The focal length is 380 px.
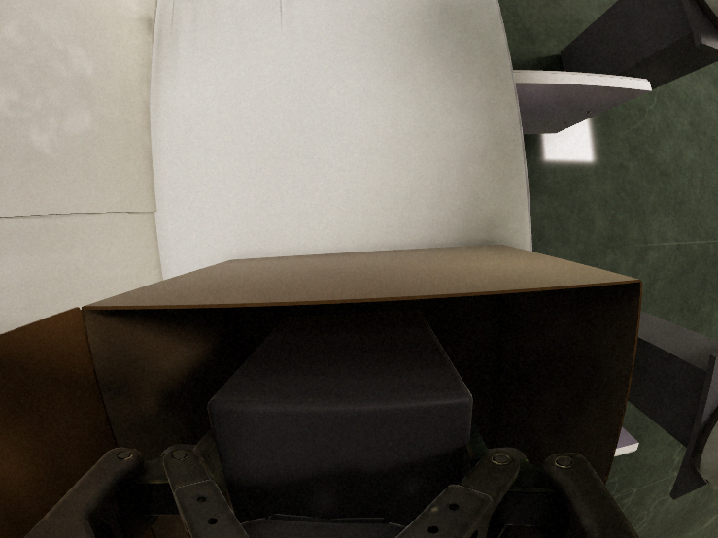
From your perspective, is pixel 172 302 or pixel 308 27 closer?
pixel 172 302

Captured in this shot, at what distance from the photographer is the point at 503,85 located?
0.292m

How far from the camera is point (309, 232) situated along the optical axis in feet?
1.045

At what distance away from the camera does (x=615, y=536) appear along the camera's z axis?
0.054m

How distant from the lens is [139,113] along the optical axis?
0.292 meters

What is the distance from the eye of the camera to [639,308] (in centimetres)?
12.5

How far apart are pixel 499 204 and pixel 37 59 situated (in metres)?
0.378

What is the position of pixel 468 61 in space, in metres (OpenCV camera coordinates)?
(0.098, -0.185, 0.291)

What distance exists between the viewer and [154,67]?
0.303 m

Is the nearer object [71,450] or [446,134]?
[71,450]

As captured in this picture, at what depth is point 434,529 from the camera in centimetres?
6.6

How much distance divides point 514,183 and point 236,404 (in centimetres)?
28.6

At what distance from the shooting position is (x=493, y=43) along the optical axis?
0.941ft

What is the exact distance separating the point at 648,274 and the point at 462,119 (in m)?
0.807

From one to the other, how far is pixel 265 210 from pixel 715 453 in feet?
1.999

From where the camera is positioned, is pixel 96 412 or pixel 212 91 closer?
pixel 96 412

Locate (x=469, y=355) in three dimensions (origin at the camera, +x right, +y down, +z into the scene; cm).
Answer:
(9.9, 7.8, 32.1)
